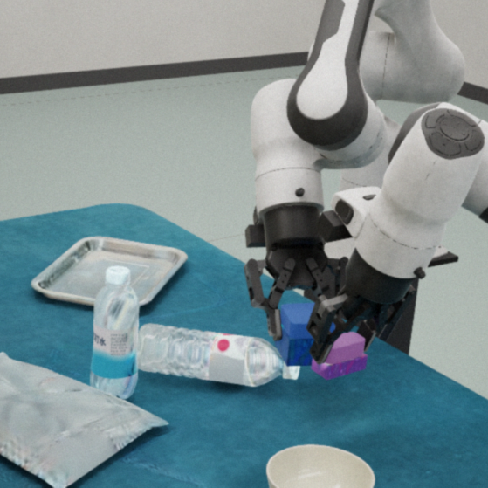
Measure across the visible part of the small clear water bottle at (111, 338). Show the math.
Actual size ≈ 5.5 cm
Edge pixels: (93, 338), (137, 340)
Size in pixels = √((137 − 93)² + (340 − 338)²) = 44 px
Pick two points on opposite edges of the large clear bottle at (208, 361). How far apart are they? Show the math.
Actual size ≈ 6.3 cm
Edge pixels: (206, 379), (213, 331)
Size in pixels = √((213 − 206)² + (379 − 331)²) = 49 px
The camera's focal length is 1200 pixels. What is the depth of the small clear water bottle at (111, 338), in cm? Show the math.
Depth = focal length × actual size / size in pixels = 1200 × 5.5 / 44 = 150.0 cm
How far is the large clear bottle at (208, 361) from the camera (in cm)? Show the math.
Depth = focal length × actual size / size in pixels = 1200 × 6.3 / 49 = 154.3 cm
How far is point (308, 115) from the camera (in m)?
1.459
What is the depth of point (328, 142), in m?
1.469
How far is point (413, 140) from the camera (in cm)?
123.3
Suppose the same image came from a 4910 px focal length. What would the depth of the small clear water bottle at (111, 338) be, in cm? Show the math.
Depth = focal length × actual size / size in pixels = 4910 × 5.5 / 44 = 613.8 cm
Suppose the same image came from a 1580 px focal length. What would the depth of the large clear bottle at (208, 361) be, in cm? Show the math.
Depth = focal length × actual size / size in pixels = 1580 × 6.3 / 49 = 203.1 cm
